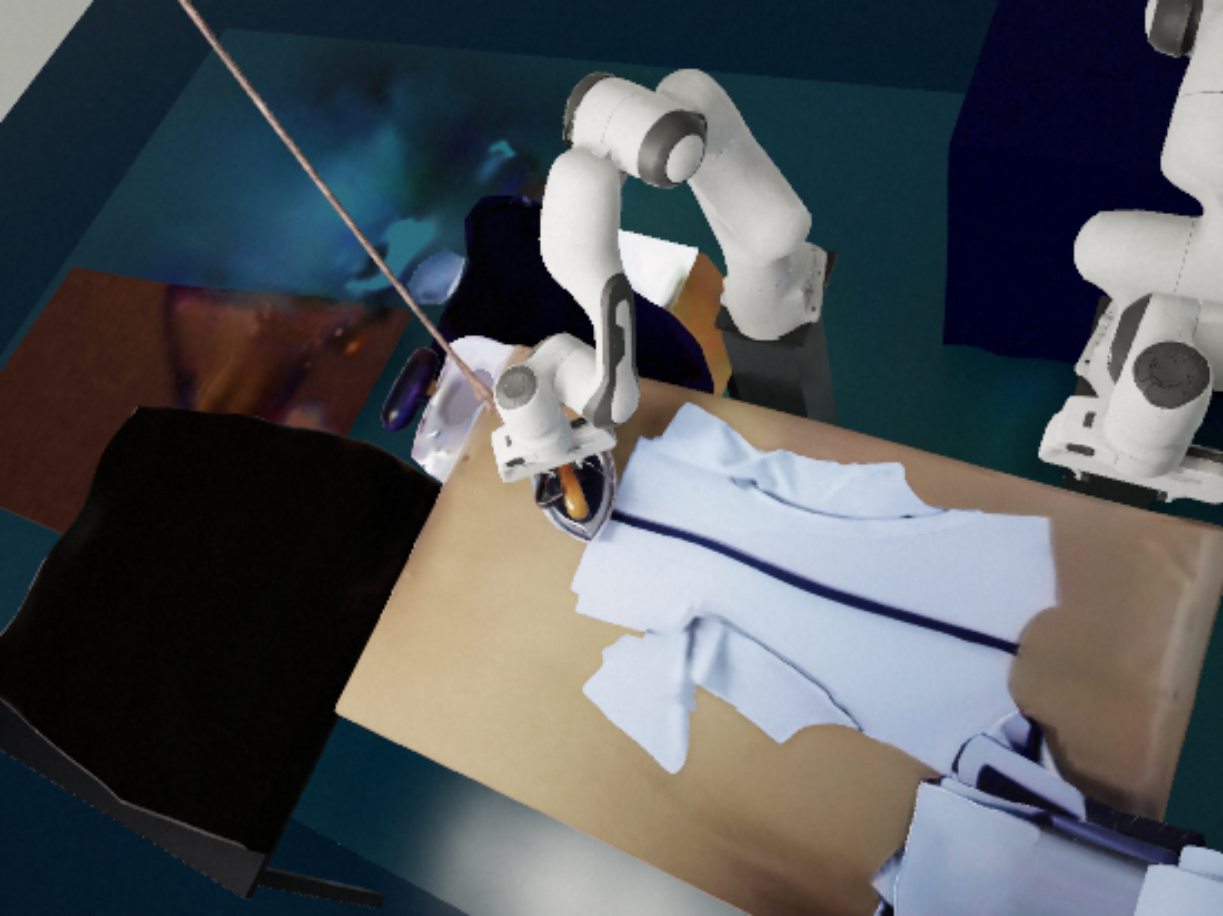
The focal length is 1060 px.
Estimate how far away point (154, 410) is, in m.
2.445
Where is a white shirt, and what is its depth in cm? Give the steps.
Location: (886, 636)
Edges: (582, 560), (1011, 683)
Apparent size = sqrt((1011 - 582)**2 + (683 - 560)**2) = 446 px
Physical size ~ 68.5 cm
Distance = focal length * physical size / apparent size = 1060 * 68.5 / 446 = 162.8 cm
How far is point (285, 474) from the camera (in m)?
2.219
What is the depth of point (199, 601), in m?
2.139
